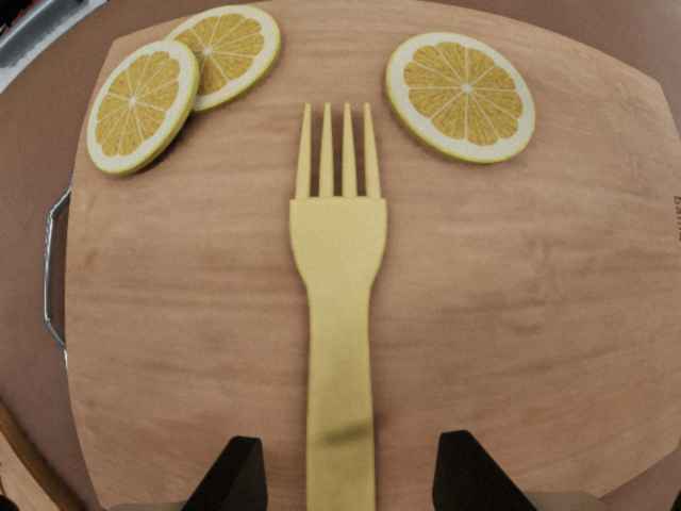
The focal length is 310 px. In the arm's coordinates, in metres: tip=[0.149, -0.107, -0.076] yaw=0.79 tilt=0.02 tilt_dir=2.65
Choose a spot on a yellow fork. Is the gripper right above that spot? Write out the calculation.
Yellow fork: pixel (335, 404)
Where the gripper would land: (348, 429)
Error right in the picture ≈ -0.003 m
Error up in the picture ≈ 0.009 m
Picture right, in the arm's axes = (cos(yaw), sin(yaw)) = (cos(0.79), sin(0.79)) = (0.704, 0.710)
Picture up, in the arm's axes = (-sin(yaw), cos(yaw)) = (-0.710, 0.704)
Move = error right × picture right + error up × picture up = -0.003 × (0.704, 0.710) + 0.009 × (-0.710, 0.704) = (-0.009, 0.004) m
Target = tip + move = (0.149, -0.107) + (-0.009, 0.004) = (0.140, -0.103) m
Distance to move = √((-0.009)² + 0.004²) = 0.010 m
Lined up (within 0.02 m)? 0.010 < 0.02, so yes
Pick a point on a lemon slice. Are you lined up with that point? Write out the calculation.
Lemon slice: pixel (464, 88)
Where the gripper would land: (348, 429)
Error right in the picture ≈ 0.042 m
Error up in the picture ≈ 0.110 m
Picture right, in the arm's axes = (cos(yaw), sin(yaw)) = (cos(0.79), sin(0.79)) = (0.704, 0.710)
Picture up, in the arm's axes = (-sin(yaw), cos(yaw)) = (-0.710, 0.704)
Move = error right × picture right + error up × picture up = 0.042 × (0.704, 0.710) + 0.110 × (-0.710, 0.704) = (-0.049, 0.107) m
Target = tip + move = (0.149, -0.107) + (-0.049, 0.107) = (0.100, 0.000) m
Distance to move = √((-0.049)² + 0.107²) = 0.118 m
Lined up (within 0.02 m)? 0.118 ≥ 0.02, so no
